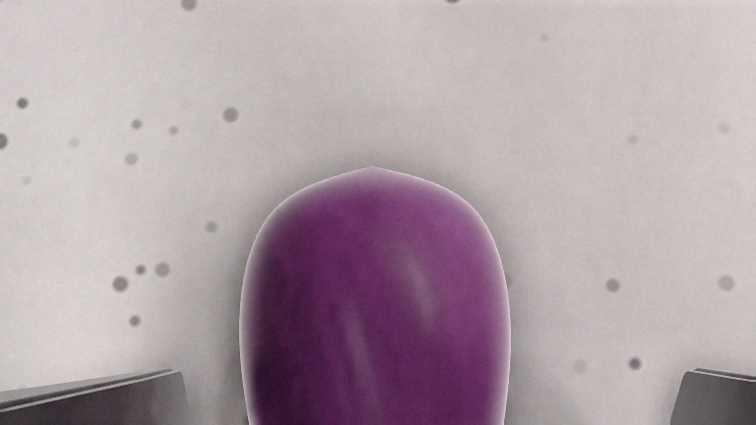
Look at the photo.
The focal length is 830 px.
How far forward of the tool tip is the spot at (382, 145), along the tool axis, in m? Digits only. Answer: 0.039
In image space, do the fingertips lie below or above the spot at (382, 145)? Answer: Below
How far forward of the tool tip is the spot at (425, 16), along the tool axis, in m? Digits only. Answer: 0.055
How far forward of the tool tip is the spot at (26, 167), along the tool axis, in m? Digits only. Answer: 0.037
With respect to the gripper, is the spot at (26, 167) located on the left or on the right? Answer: left
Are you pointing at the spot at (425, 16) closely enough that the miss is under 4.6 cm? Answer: Yes
